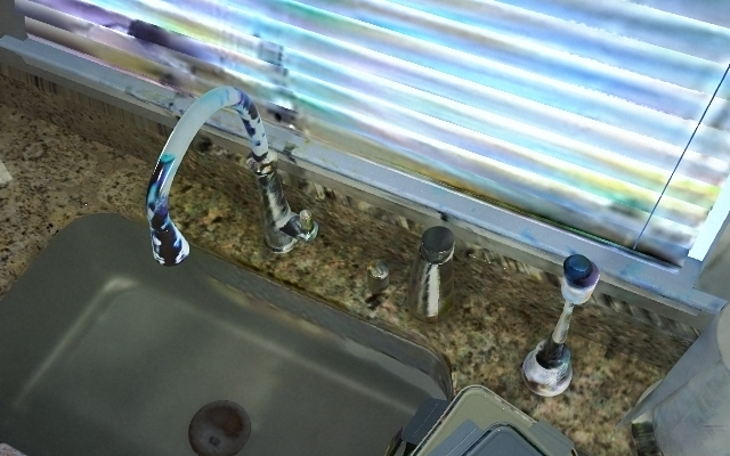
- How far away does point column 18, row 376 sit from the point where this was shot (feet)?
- 4.8 ft.
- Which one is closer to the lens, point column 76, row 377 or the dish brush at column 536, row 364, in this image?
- The dish brush at column 536, row 364.
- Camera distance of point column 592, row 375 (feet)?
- 3.9 ft.
